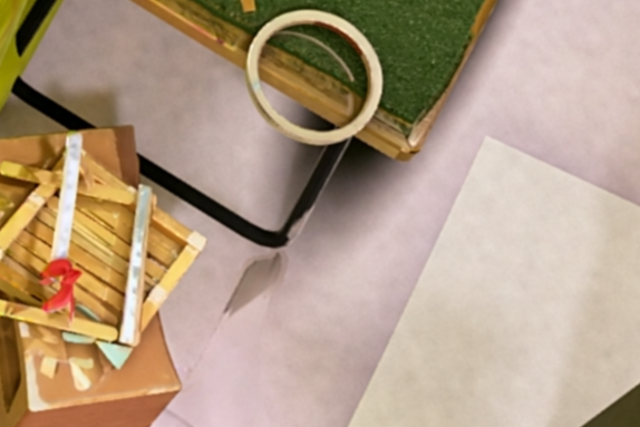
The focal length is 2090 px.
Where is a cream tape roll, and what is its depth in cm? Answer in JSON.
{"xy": [326, 17], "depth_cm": 140.4}
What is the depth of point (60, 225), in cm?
132.5
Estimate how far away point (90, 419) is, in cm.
138.9
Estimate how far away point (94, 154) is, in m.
1.438
